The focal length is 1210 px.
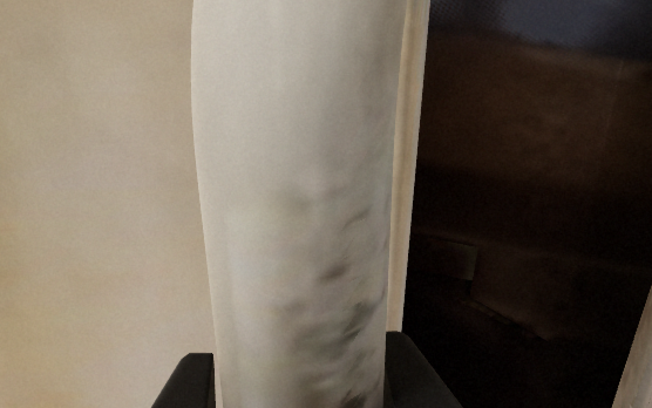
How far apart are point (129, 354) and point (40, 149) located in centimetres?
4.1

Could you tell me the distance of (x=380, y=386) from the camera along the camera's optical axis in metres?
0.110

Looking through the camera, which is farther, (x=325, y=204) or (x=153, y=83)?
(x=153, y=83)

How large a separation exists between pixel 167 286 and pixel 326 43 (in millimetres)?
93

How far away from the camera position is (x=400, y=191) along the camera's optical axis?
144 millimetres

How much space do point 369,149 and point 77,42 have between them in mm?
64

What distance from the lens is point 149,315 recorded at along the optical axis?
173mm

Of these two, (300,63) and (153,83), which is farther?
(153,83)

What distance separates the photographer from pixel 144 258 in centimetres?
16.4

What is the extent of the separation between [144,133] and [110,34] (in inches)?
0.59

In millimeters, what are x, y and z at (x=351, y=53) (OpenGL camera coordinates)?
(2, 10, -80)

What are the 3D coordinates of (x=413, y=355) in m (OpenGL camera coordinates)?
(0.009, -0.015, -0.120)

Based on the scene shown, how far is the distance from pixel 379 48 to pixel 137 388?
4.61 inches

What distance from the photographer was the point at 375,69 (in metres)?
0.082

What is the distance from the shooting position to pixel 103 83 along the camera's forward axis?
0.143 metres

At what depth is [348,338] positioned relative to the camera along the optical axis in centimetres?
9.9

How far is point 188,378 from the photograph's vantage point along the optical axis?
121 millimetres

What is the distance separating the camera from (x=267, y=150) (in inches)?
3.28

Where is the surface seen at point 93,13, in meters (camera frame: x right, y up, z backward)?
(-0.026, 0.022, -0.136)

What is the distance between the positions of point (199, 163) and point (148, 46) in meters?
0.051
